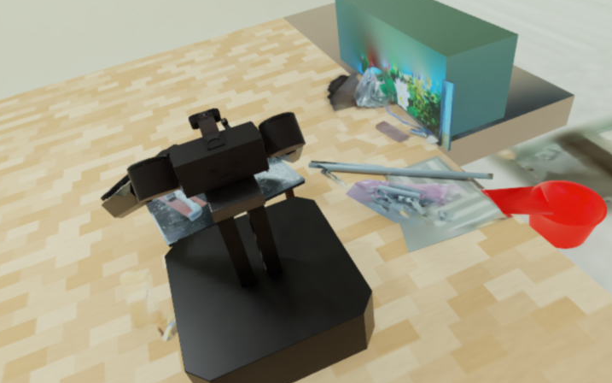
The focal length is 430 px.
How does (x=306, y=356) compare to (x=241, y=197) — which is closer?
(x=241, y=197)

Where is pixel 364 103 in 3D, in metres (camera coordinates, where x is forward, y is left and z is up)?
(2.620, -0.353, 0.537)

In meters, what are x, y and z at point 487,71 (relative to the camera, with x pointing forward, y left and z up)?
(2.122, -0.894, 0.590)

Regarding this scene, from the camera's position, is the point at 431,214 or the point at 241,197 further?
the point at 431,214

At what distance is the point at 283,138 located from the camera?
1.27m

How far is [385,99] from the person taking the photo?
2.58 meters

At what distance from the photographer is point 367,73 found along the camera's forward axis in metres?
2.61

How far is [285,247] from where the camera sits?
1.54 meters

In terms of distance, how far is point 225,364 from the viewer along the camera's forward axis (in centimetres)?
124.3

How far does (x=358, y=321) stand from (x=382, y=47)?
1.75 meters

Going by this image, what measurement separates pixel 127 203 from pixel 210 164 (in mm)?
345

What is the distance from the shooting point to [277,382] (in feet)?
4.44

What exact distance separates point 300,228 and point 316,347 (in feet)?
1.46

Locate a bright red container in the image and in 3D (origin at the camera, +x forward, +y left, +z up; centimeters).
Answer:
[564, 207], at (204.0, -121.7, -7.4)

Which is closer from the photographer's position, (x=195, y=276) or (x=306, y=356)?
(x=306, y=356)

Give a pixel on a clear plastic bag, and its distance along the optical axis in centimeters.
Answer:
[376, 91], 257.3 centimeters

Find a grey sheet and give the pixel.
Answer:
[463, 193]

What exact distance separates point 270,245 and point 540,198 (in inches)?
50.99

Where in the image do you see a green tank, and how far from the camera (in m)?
[412,37], 2.202 m

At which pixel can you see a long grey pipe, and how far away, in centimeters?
(440, 173), 205.7 centimeters

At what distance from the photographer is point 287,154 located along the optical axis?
1.40m

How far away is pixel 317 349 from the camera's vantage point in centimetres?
132.3
